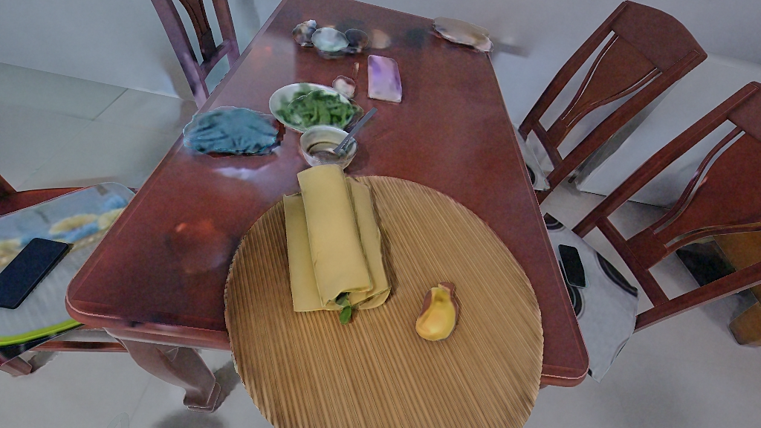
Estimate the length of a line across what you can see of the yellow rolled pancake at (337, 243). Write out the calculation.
Actual size: about 14.6 cm
Endpoints: (287, 250), (381, 238)
Apparent size = sqrt((381 - 287)^2 + (250 - 238)^2) = 95 px
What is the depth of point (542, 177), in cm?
127.2
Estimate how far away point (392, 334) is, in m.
0.477
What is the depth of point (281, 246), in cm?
53.3
